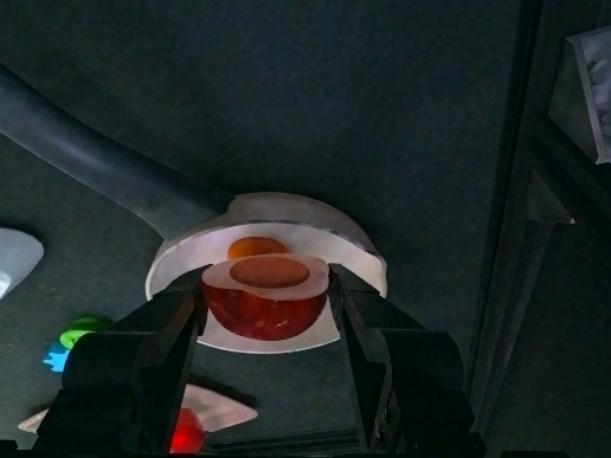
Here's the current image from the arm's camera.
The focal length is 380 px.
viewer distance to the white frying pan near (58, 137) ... 10.4 centimetres
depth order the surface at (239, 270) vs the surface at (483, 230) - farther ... the surface at (483, 230)
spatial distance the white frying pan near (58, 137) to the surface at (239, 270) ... 8.0 centimetres
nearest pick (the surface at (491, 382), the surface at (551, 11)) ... the surface at (551, 11)
